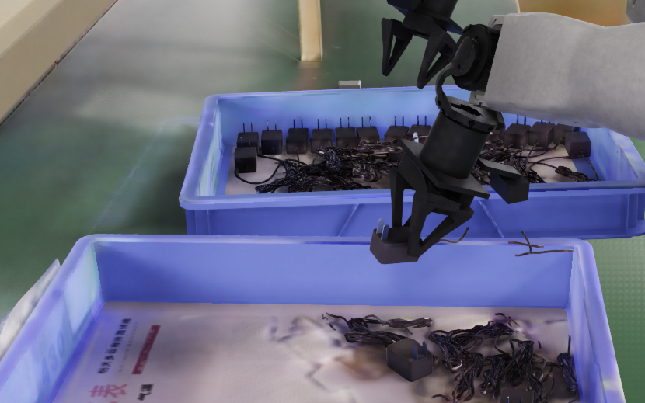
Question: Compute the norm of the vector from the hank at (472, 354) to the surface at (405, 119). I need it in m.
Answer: roughly 0.69 m

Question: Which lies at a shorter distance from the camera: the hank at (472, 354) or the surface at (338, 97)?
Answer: the hank at (472, 354)

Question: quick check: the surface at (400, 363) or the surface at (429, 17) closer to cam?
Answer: the surface at (400, 363)

